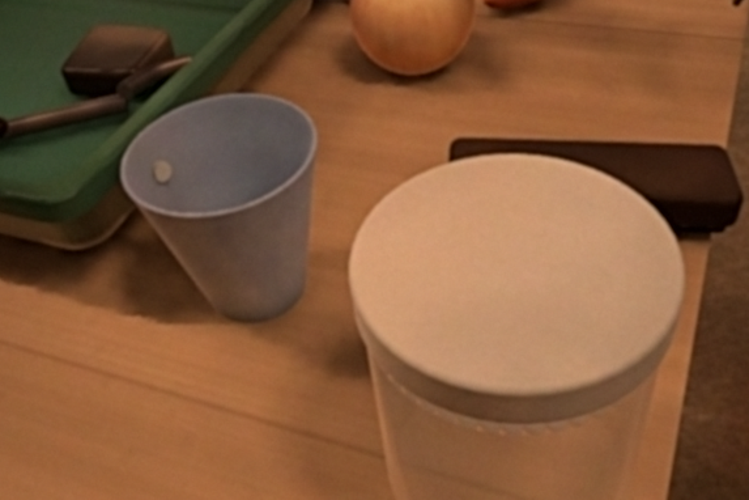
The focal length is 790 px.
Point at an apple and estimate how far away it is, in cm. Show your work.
Pixel: (390, 12)
Edges: (350, 13), (475, 13)
Span in pixels = 475 − 350 = 125 px
True span ≈ 6.8 cm
Distance = focal length × true span ÷ span in pixels = 790 × 6.8 ÷ 125 = 43.0 cm
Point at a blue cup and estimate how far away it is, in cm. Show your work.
Pixel: (216, 186)
Edges: (182, 107), (307, 273)
Span in pixels = √((307 − 182)² + (273 − 107)²) = 208 px
True span ≈ 8.4 cm
Distance = focal length × true span ÷ span in pixels = 790 × 8.4 ÷ 208 = 31.9 cm
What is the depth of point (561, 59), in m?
0.453
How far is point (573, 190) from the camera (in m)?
0.219
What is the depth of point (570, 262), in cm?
19.9
